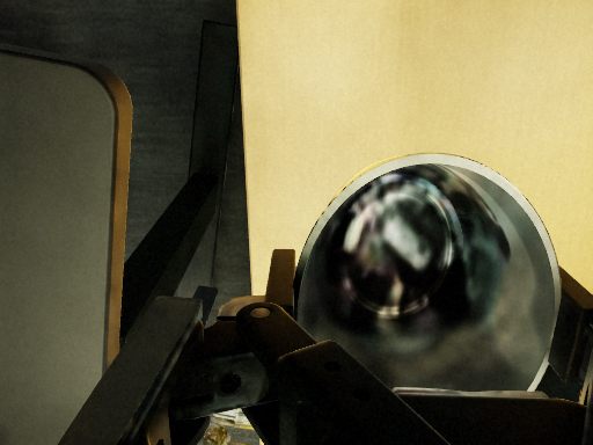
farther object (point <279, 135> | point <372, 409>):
Point <279, 135>
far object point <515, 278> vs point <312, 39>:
Point <312, 39>
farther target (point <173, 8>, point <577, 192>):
Point <173, 8>
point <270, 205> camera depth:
281 millimetres
